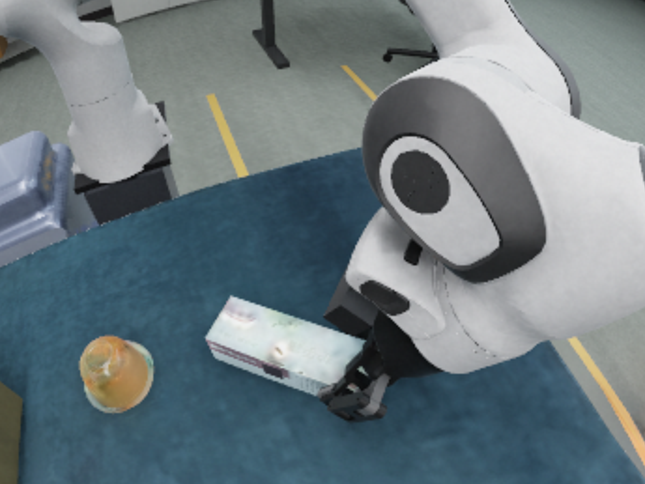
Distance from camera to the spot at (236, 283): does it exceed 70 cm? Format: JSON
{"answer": false}
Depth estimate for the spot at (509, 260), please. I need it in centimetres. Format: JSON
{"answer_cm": 20.2}
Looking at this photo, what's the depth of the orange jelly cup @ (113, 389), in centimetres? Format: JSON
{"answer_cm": 42.5}
